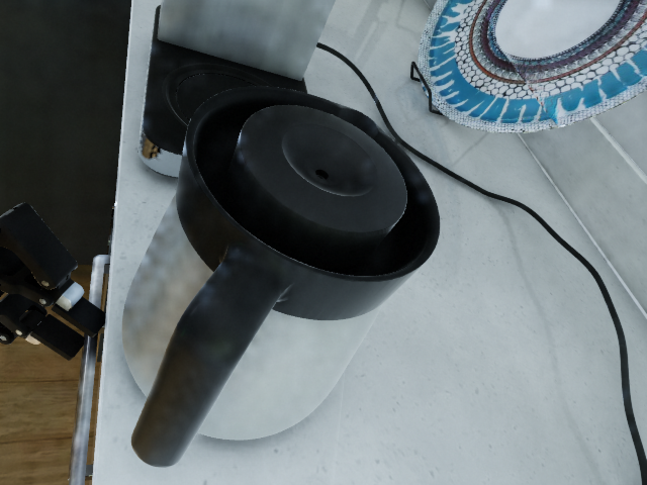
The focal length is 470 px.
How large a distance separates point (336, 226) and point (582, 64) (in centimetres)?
60.3

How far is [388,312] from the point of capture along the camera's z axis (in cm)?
43.1

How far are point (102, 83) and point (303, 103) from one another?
72.7 cm

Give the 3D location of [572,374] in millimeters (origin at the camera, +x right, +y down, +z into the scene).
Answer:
(255, 135, 479)

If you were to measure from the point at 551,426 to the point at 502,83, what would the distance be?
0.49m

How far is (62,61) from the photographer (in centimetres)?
80.2

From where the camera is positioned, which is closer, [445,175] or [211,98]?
[211,98]

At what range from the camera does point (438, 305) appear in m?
0.46

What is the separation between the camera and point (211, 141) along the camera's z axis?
240 millimetres

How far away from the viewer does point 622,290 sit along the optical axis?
2.059 feet

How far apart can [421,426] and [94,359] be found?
0.861 feet

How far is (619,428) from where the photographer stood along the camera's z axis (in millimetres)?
456

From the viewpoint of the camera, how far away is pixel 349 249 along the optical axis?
213mm

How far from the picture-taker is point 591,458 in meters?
0.42

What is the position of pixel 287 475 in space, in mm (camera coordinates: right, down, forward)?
(-23, 151, 304)

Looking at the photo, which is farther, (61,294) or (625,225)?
(625,225)

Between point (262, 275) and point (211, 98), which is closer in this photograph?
point (262, 275)

